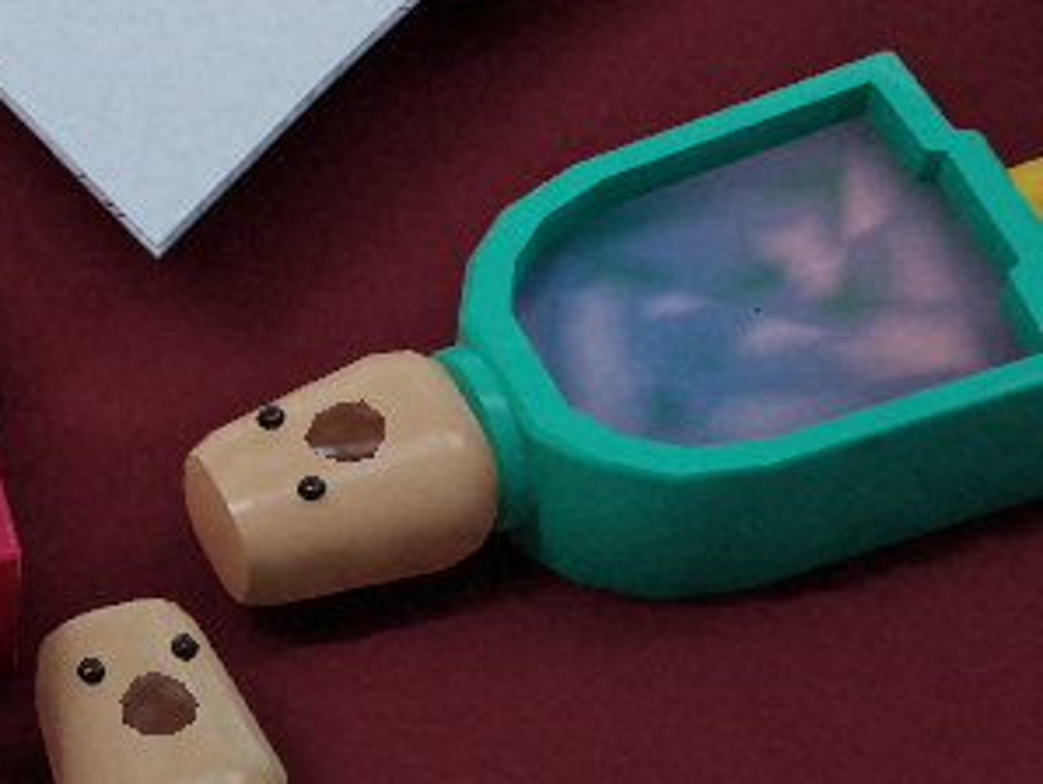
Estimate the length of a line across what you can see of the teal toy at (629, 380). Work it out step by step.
True span: about 5.7 cm
Edges: (563, 171), (697, 594)
Span in pixels = sqrt((697 - 563)^2 + (594 - 171)^2) = 444 px
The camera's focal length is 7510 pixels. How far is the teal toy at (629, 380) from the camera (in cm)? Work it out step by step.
Depth = focal length * true span / span in pixels = 7510 * 5.7 / 444 = 96.4 cm
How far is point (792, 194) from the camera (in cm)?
97.2
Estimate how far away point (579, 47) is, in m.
1.015
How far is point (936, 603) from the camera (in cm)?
95.4
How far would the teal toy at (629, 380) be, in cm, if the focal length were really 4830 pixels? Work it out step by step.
Depth = focal length * true span / span in pixels = 4830 * 5.7 / 444 = 62.0 cm
